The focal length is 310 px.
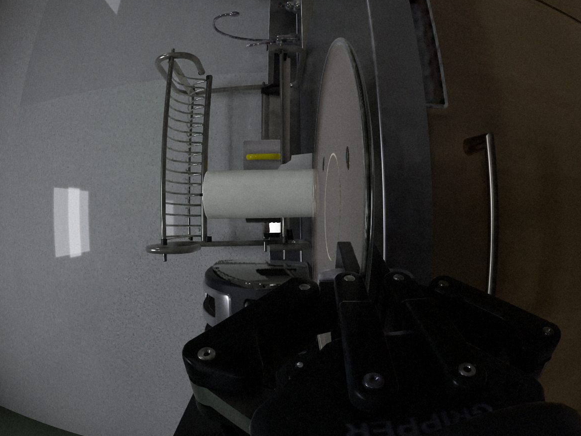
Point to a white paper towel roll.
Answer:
[278, 193]

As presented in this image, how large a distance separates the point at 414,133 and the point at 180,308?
92.4 centimetres

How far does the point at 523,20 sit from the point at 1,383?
6.786ft

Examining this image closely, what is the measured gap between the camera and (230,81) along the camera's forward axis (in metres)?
0.93

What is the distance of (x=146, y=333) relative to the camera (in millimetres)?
932

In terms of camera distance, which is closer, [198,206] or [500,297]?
[500,297]

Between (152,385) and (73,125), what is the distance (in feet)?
3.19

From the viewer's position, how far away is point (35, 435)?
2.667 feet

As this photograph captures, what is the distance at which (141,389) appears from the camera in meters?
0.93

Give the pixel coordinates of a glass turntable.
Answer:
[334,209]

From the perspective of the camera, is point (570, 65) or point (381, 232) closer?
point (381, 232)

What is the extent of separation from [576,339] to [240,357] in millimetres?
410

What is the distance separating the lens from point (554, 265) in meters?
0.24

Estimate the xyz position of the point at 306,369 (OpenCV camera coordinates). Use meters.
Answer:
(0.004, 0.041, 0.079)

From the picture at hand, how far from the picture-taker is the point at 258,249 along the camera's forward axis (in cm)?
94.3

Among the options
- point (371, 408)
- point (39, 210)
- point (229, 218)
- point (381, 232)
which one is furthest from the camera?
point (39, 210)

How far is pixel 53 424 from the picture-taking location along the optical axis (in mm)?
915

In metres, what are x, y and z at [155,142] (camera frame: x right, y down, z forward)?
(-0.434, -0.242, 0.926)

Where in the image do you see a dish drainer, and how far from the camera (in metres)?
(271, 100), 0.844 metres

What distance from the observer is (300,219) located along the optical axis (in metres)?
0.92
